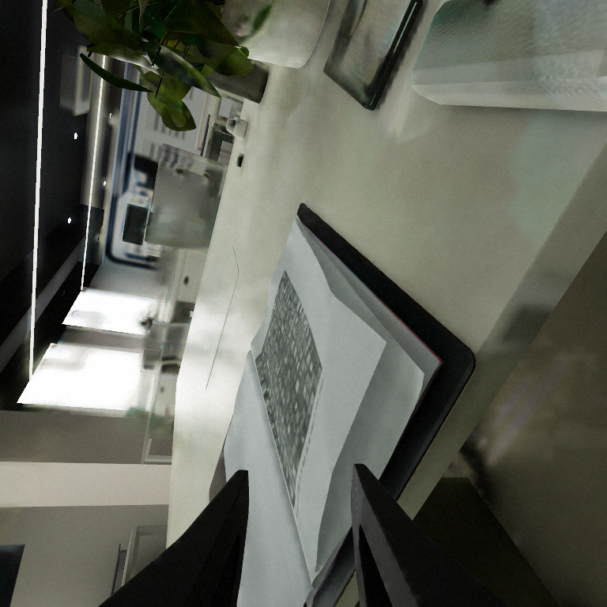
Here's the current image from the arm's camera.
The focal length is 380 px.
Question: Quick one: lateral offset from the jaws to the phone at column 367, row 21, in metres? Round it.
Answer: 0.05 m right

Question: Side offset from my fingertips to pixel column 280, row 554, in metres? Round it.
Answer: 0.02 m left

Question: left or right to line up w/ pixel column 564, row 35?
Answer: Right

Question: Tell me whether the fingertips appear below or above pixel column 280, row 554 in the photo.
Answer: Above

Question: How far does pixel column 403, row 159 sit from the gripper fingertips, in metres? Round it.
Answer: 0.22 m

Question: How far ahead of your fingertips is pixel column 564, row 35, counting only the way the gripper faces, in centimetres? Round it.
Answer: 6 cm

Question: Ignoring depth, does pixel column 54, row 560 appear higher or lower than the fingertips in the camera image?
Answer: Lower

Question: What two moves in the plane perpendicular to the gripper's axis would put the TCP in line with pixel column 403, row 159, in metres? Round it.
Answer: 0.07 m right; 0.09 m up

